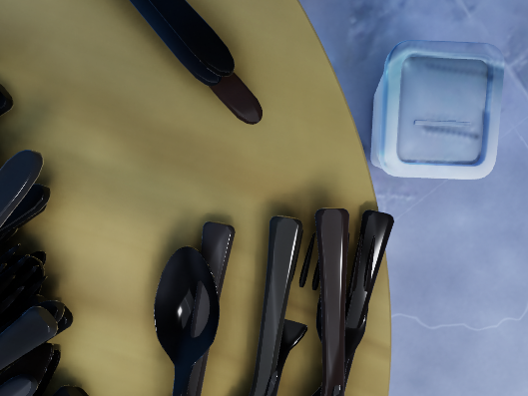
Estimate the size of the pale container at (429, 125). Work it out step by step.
Real size ≈ 25.3 cm
Edge pixels: (433, 178), (441, 41)
Apparent size = √((441 − 433)² + (178 − 41)²) = 137 px
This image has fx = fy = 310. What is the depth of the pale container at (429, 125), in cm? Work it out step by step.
Depth = focal length × real size / apparent size = 310 × 25.3 / 137 = 57.2 cm
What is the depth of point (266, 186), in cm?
13.4
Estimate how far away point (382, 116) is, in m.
0.611
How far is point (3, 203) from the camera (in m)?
0.110
